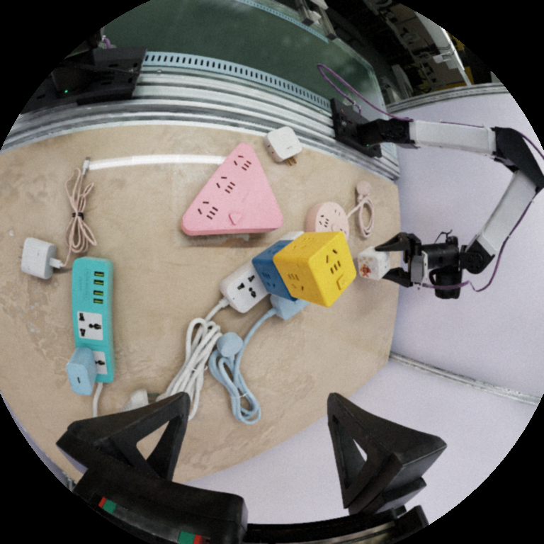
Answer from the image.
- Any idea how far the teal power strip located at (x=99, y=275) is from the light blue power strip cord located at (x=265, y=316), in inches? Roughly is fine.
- About 10in.
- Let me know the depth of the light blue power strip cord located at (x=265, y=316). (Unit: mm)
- It's roughly 322mm from the lens.
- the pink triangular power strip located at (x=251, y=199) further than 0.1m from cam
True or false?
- True
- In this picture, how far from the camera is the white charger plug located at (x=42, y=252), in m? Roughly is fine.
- 0.13m.
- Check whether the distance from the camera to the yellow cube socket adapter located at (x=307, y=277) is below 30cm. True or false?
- True
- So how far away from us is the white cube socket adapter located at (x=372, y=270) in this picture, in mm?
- The camera is 401mm from the white cube socket adapter located at (x=372, y=270).
